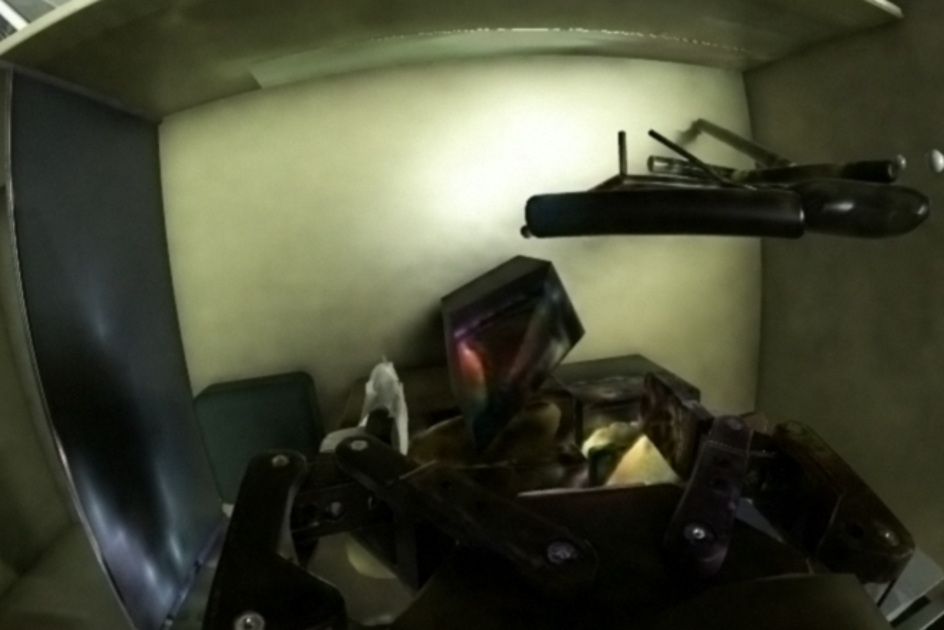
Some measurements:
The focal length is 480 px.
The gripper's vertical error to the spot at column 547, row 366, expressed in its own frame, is 18 mm down.
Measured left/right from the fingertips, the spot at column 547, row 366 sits 27 mm right.
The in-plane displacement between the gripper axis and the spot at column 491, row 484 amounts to 1 mm left and 69 mm down.
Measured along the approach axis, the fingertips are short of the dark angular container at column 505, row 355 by 46 mm.
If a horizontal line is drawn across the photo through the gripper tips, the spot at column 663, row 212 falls above it.
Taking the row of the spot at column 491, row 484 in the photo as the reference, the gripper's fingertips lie above it.
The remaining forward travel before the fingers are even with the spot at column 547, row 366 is 52 mm.
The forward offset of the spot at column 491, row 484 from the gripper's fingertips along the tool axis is 28 mm.
